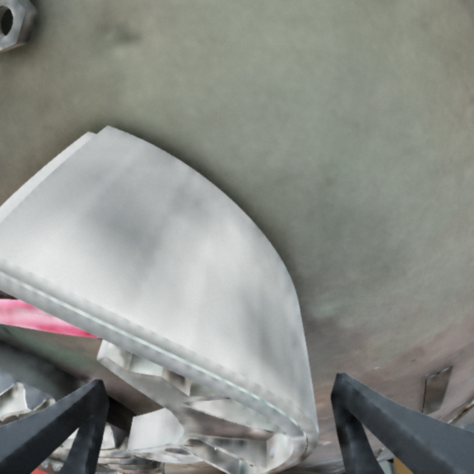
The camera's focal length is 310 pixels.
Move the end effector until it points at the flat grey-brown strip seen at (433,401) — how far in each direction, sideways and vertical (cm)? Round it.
right by 19 / down by 11

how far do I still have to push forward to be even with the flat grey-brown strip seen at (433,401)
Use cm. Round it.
7

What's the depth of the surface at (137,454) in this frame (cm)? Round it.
15

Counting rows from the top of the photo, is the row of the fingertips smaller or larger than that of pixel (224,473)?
smaller

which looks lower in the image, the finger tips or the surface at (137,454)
the surface at (137,454)

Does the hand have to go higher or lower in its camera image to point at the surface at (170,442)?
down

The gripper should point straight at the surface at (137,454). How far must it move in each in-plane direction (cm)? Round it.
left by 5 / down by 9

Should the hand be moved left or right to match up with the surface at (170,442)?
left

